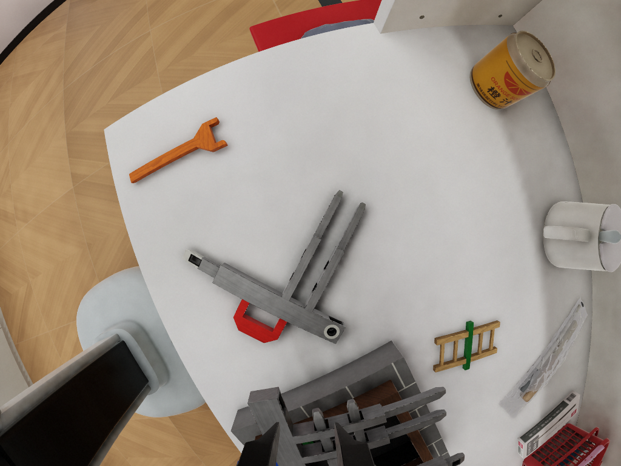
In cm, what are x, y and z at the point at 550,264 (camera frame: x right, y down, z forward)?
(32.2, 4.2, 27.4)

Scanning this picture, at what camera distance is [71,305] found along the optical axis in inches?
39.40

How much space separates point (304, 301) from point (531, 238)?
288 millimetres

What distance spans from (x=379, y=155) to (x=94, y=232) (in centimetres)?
126.7

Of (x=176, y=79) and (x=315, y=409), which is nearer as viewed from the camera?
(x=315, y=409)

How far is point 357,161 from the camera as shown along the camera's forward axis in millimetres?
261

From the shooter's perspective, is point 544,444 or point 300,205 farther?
point 544,444

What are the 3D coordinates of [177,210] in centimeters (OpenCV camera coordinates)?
(-13.4, -2.3, 25.8)

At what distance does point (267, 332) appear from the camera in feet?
0.833

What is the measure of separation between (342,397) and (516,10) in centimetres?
51.8

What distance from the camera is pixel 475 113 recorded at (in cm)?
26.2

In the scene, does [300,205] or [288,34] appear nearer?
[300,205]

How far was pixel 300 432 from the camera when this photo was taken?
15.6cm

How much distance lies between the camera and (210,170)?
257mm

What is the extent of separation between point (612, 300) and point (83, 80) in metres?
1.997

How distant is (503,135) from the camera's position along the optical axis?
26.4 centimetres

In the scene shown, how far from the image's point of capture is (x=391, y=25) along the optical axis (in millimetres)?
239
